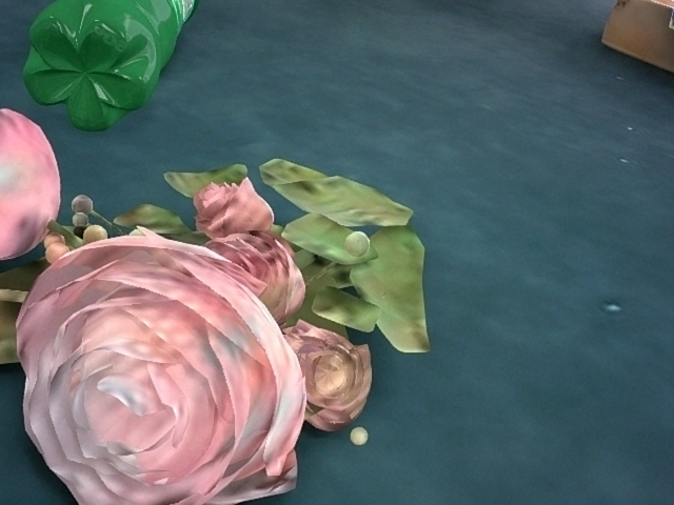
Query: Tell me the distance from the viewpoint to the pink flowers located at (139,386). Answer in centimeters.
Result: 16.9
Query: Farther one, the point at (189,263) or the point at (277,309)?
Result: point at (277,309)
Query: Distance of the point at (216,367) from the lens, in centimeters?
Result: 17.3
Query: Tell which is farther away: the point at (348,413) or the point at (92,492).
Result: point at (348,413)
Query: please estimate depth for the point at (276,266)
Answer in centimeters.
Result: 21.4
Query: camera to the point at (288,308) distance pls
Answer in centimeters.
Result: 21.5
Query: I need the actual distance from the point at (288,308) to the point at (189,263), not the on-screen one. Answer in centimeters.
Result: 4.8
Query: Distance between the point at (348,413) and the pink flowers located at (139,386) please
Answer in centimeters.
Result: 7.6
